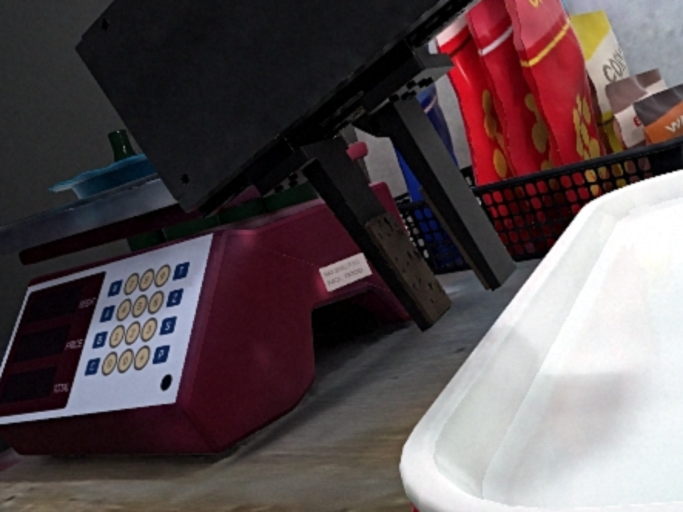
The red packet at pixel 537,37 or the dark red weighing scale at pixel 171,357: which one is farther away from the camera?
the red packet
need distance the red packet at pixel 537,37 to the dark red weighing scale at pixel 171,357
479 mm
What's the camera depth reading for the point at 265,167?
304 mm
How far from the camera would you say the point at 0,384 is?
650 mm
